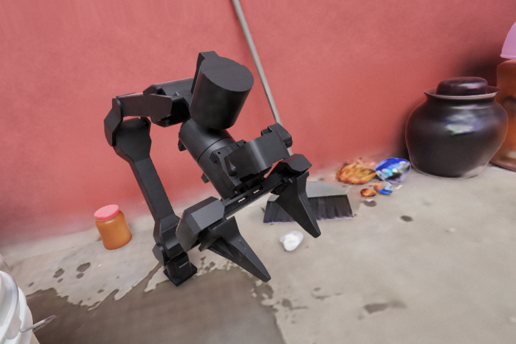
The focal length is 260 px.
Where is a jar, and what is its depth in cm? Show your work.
Pixel: (111, 225)
Opposite edges: (105, 206), (120, 247)
Apparent size = √((120 − 105)² + (247 − 206)²) = 44 px
Physical size ≈ 13.2 cm
Depth = focal length × physical size / apparent size = 260 × 13.2 / 44 = 78.0 cm
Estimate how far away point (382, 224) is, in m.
0.725
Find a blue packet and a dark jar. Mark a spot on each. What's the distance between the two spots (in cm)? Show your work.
Blue packet: pixel (393, 171), depth ≈ 89.0 cm
Dark jar: pixel (451, 111), depth ≈ 81.0 cm
Offset across the image ≈ 23.0 cm
Depth offset = 89.0 − 81.0 = 8.0 cm
Total distance = √(offset across the image² + depth offset²) = √(23.0² + 8.0²) = 24.4 cm
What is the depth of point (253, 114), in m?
0.882
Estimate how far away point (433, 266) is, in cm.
57.7
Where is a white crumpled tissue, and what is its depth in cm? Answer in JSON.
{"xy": [291, 241], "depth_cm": 68.5}
